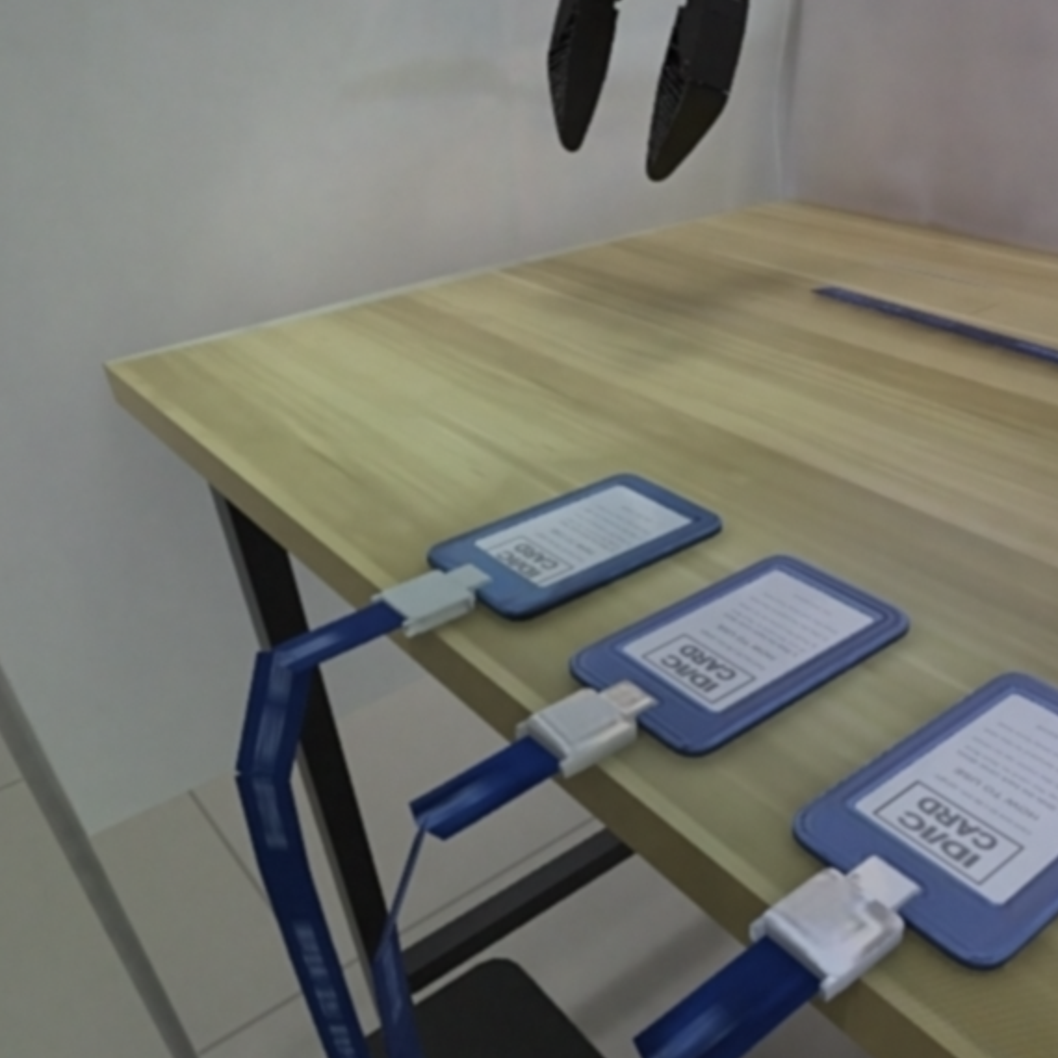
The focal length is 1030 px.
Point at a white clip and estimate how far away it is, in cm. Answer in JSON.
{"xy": [416, 596], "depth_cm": 38.4}
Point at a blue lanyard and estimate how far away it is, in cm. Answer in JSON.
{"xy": [266, 711], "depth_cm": 36.4}
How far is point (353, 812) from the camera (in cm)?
83.9
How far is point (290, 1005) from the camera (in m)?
1.127
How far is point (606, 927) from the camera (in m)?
1.200
